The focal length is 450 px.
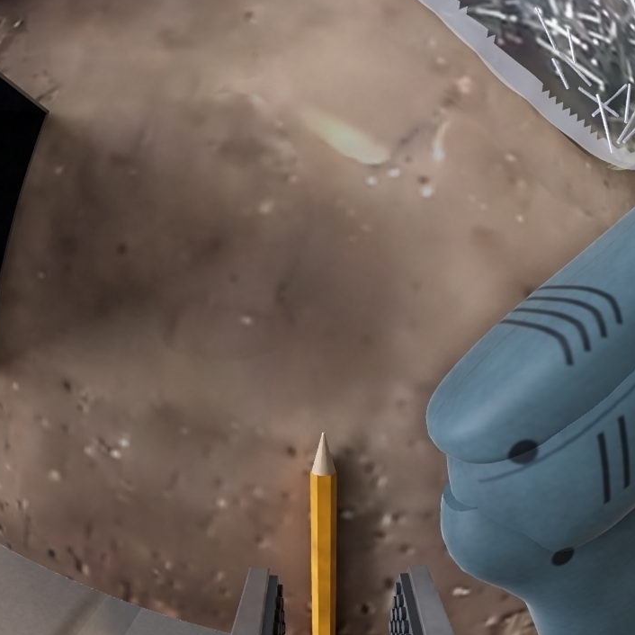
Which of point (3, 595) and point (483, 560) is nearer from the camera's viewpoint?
point (483, 560)

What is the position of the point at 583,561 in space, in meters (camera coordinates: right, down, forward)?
(0.069, 0.065, 0.092)

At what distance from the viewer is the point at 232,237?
0.425 feet

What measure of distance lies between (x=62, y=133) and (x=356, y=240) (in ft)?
0.353

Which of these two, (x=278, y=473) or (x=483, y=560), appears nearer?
(x=483, y=560)

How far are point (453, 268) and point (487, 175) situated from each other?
3.2 centimetres

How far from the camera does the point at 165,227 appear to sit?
12.9cm

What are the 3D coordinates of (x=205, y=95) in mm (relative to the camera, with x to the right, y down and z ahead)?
(-36, -71, 129)

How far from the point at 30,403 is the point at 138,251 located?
65 mm

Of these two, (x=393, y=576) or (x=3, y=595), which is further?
(x=3, y=595)

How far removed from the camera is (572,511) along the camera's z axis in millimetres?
86

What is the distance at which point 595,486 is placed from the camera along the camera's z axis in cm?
8.4

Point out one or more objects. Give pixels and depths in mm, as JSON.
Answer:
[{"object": "yellow pencil", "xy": [322, 506], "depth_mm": 123}, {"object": "blue gray electric drill", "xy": [532, 523], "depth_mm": 90}]

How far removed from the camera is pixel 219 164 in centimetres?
12.9

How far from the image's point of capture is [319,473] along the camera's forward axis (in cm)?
12.3

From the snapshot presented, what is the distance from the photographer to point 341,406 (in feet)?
0.425

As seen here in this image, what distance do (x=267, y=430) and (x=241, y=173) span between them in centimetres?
7.7

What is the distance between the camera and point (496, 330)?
11.3 centimetres
